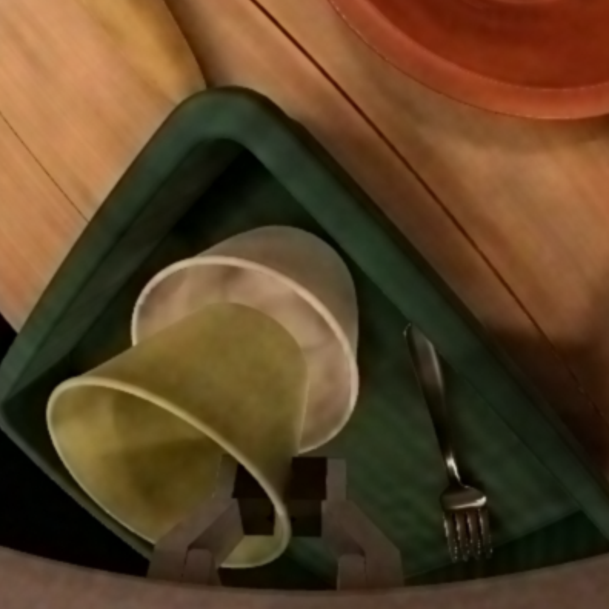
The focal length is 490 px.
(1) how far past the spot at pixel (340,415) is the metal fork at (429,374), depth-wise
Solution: 0.058 metres.
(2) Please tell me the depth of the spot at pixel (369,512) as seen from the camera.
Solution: 0.312 metres.
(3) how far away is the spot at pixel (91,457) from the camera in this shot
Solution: 0.153 metres.
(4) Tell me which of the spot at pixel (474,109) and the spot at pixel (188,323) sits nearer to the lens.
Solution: The spot at pixel (188,323).
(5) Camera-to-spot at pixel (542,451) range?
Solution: 0.171 metres.
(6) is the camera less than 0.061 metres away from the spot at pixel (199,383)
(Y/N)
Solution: N.
